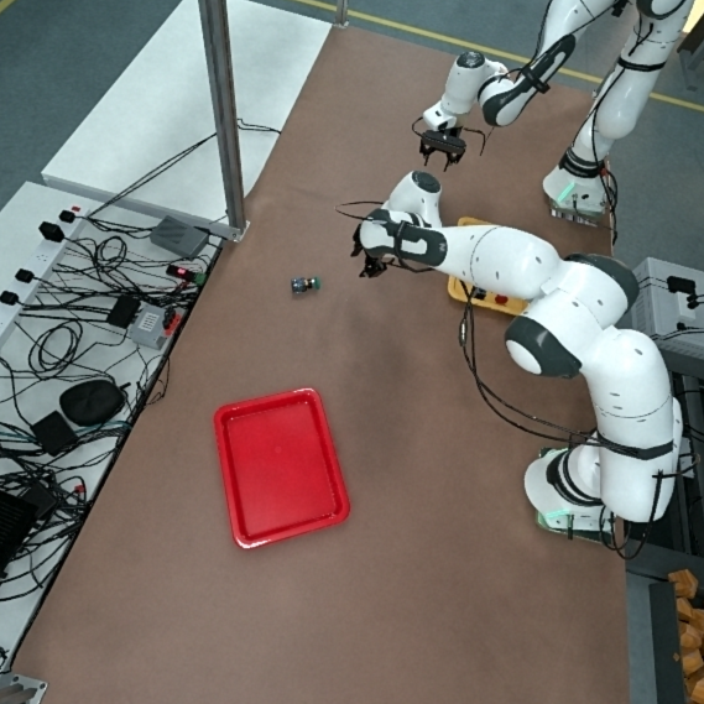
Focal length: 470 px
the power supply box at <144, 334> z distance from camera (mm)	1185
the red tray at <269, 467> z distance from camera (mm)	1122
the point at <210, 279> z distance from camera (mm)	1334
the point at <98, 244> z distance from camera (mm)	1344
the point at <293, 504> z distance from camera (mm)	1093
the point at <479, 73> z distance from camera (mm)	1195
